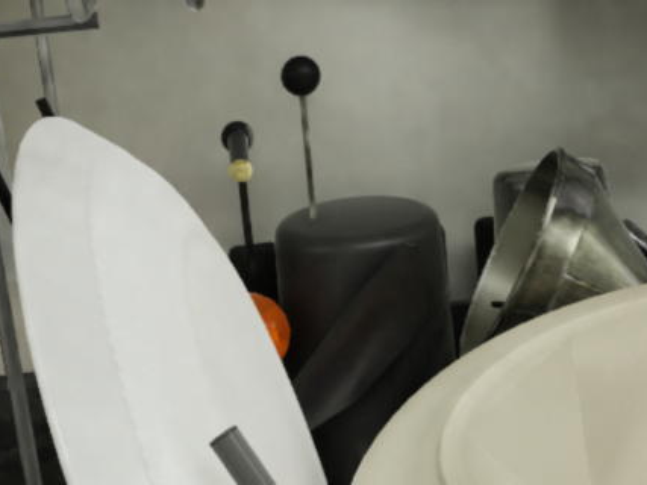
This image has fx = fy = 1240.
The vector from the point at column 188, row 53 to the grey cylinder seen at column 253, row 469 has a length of 41.1 cm.
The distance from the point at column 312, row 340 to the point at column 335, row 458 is 6.1 cm.
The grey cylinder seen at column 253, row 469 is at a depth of 29.3 cm.
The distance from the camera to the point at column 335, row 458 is 60.8 cm.
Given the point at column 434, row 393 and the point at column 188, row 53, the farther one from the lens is the point at column 188, row 53.
